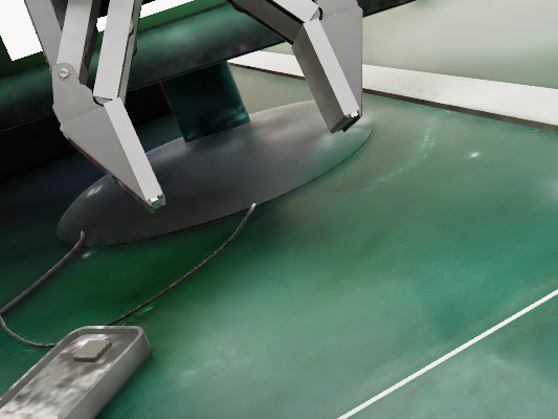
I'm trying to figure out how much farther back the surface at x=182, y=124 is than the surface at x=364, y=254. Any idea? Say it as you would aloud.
twenty-three centimetres

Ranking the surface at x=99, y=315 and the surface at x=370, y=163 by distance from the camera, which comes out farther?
the surface at x=370, y=163

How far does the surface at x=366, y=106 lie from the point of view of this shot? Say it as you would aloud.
fifty-four centimetres

